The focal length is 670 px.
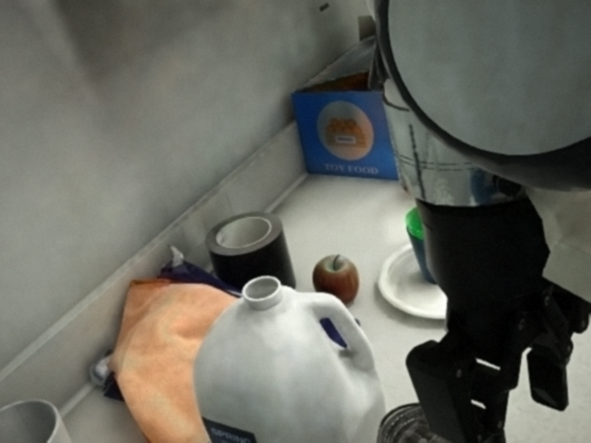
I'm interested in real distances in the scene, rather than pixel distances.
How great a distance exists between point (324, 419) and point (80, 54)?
1.809ft

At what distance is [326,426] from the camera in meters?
0.540

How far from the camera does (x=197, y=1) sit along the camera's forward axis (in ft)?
3.283

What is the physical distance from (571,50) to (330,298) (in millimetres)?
452

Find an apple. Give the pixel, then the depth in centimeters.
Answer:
(342,271), 89.5 centimeters

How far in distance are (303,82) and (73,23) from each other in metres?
0.541

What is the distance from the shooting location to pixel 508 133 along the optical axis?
166 mm

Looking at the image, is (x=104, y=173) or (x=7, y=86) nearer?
(x=7, y=86)

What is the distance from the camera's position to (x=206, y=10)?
1.020 meters

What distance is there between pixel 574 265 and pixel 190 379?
1.944 ft

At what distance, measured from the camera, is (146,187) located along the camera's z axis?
95.3 centimetres

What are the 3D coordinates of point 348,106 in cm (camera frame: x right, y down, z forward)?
(9.2, -19.9, 116.1)

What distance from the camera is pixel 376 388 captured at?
618mm

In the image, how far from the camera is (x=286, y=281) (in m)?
0.951

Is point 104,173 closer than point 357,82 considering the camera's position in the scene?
Yes

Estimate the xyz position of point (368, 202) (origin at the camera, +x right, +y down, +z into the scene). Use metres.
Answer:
(0.125, -0.033, 1.150)

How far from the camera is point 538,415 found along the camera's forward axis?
700 mm
